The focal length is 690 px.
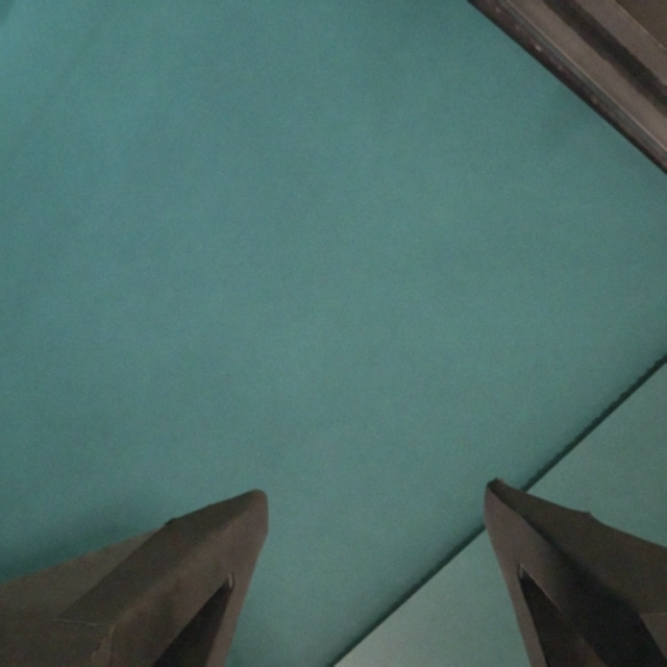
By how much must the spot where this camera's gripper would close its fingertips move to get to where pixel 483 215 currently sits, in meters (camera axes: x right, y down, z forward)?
(0.041, -0.079, 0.077)

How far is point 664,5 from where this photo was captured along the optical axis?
214 mm

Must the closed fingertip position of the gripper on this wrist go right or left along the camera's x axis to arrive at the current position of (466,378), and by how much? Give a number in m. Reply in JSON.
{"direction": "right", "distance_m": 0.038}

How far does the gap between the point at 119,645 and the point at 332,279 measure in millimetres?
172

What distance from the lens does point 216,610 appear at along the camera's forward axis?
0.128 metres

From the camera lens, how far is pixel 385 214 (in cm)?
23.7

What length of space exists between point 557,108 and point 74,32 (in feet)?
0.545

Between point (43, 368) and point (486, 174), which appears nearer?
point (486, 174)

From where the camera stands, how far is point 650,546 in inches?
4.20

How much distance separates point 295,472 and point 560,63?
169 mm

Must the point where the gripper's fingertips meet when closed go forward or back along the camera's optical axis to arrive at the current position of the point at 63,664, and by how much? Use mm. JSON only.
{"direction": "back", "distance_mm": 78}

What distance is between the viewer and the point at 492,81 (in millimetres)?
222

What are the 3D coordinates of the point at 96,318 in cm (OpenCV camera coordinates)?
(-9.0, -0.6, 26.1)

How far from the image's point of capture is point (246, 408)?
26.0 cm

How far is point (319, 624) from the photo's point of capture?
27.6 cm

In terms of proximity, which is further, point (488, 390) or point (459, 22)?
point (488, 390)

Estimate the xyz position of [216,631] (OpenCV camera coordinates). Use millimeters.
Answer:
(-21, 54, 124)

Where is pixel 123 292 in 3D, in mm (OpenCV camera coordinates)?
(-79, -15, 257)

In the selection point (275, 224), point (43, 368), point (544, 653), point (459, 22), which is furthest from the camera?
point (43, 368)

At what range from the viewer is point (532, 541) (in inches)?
4.80

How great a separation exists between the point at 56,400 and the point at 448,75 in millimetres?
190

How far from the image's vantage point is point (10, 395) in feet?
0.898

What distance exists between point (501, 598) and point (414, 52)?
19.8 centimetres

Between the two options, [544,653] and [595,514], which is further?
[595,514]

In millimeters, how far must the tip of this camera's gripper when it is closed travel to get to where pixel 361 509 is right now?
111

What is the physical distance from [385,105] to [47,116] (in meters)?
0.121

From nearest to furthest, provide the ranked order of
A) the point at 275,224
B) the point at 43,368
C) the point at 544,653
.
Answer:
the point at 544,653
the point at 275,224
the point at 43,368
